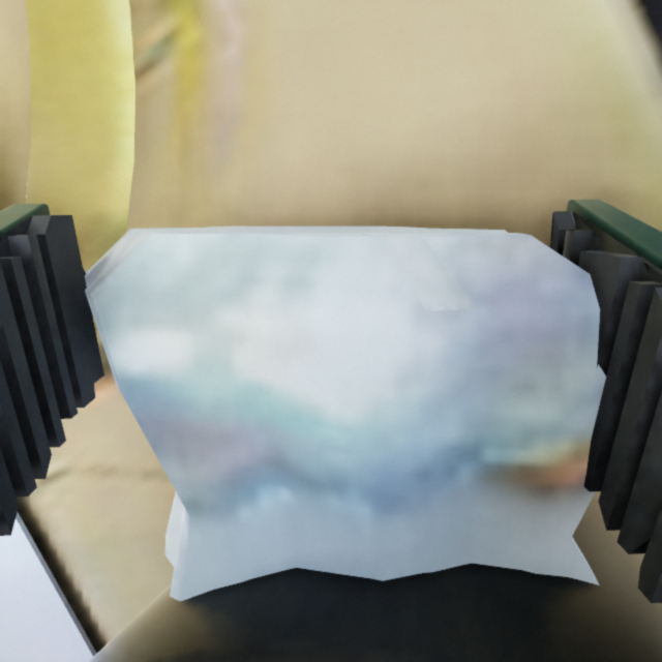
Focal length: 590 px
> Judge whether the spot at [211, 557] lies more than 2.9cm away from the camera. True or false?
True
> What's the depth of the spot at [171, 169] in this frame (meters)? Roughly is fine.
About 0.11m from the camera.
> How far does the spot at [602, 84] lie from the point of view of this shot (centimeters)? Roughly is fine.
Around 9cm.
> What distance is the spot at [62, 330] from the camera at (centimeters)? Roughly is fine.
7cm from the camera.
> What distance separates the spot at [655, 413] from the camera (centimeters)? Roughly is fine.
It's 5cm away.
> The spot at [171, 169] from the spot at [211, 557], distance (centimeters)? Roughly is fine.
7cm
